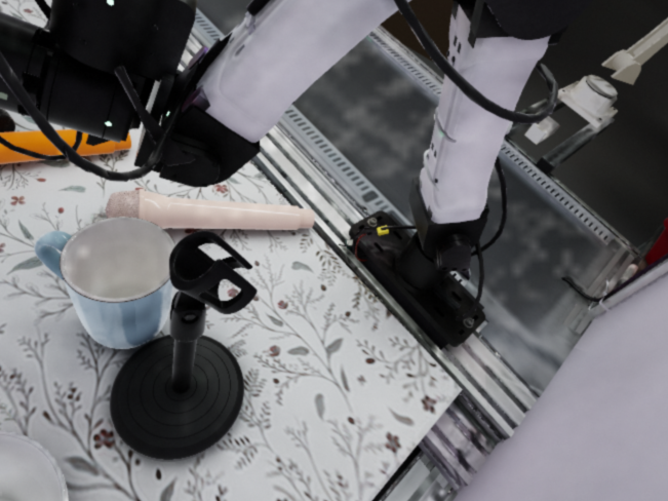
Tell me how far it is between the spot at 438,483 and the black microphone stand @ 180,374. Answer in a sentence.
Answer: It comes to 313 mm.
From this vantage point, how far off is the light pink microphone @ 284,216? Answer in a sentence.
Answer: The light pink microphone @ 284,216 sits about 550 mm away.
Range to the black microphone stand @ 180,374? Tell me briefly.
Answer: Estimated at 373 mm.
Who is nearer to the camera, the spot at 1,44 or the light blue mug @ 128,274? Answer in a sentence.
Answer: The spot at 1,44 is the nearer one.
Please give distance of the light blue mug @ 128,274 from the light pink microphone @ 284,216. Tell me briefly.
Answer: About 187 mm, straight-line.
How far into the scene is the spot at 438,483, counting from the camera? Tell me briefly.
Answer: 492 mm, roughly.
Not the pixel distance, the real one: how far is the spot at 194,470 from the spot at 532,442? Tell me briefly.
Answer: About 319 mm, straight-line.
